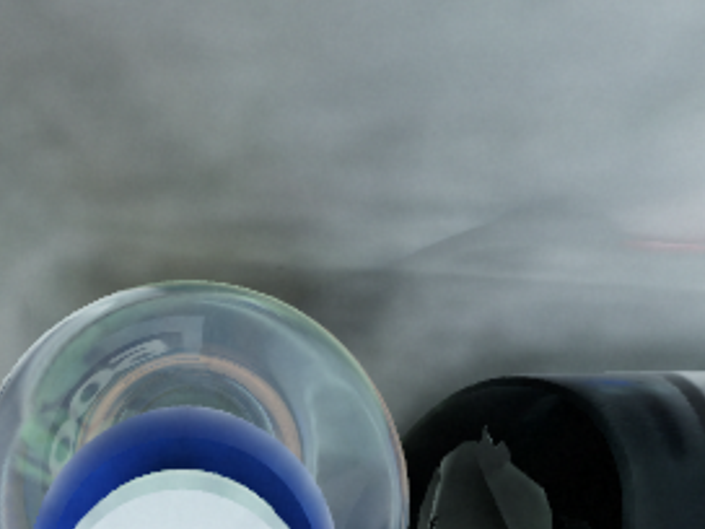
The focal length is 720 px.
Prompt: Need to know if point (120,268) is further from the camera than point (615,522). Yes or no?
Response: no

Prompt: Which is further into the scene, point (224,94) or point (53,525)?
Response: Point (224,94) is the farther one.

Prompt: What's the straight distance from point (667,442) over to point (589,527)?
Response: Estimated: 11.0 cm.

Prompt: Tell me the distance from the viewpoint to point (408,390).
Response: Approximately 27.7 cm.

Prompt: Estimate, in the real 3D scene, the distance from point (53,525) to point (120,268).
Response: I'd say 20.2 cm.

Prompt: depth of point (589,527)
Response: 27.9 cm from the camera.

